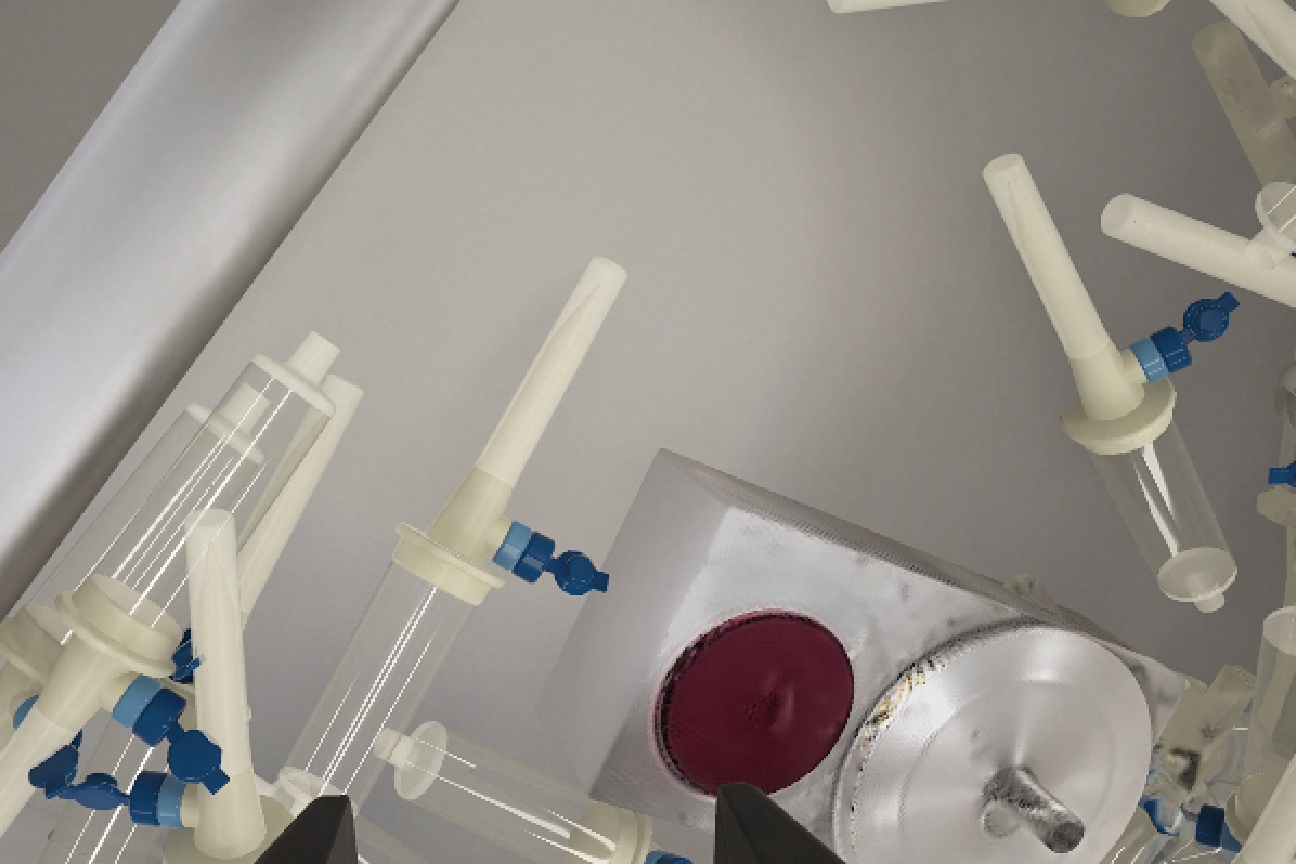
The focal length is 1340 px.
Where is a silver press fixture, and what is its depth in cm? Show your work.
Position in the image: (961, 754)
Endpoints: (583, 605), (1128, 822)
Span in pixels = √((1128 - 583)² + (822 - 605)²) = 587 px
Actual span ≈ 9.7 cm
Depth = focal length × actual span / span in pixels = 1340 × 9.7 / 587 = 22.1 cm
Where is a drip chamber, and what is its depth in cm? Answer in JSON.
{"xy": [1108, 425], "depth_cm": 22.4}
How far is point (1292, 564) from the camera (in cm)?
24.1
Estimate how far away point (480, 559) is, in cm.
19.8
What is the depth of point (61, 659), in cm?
17.5
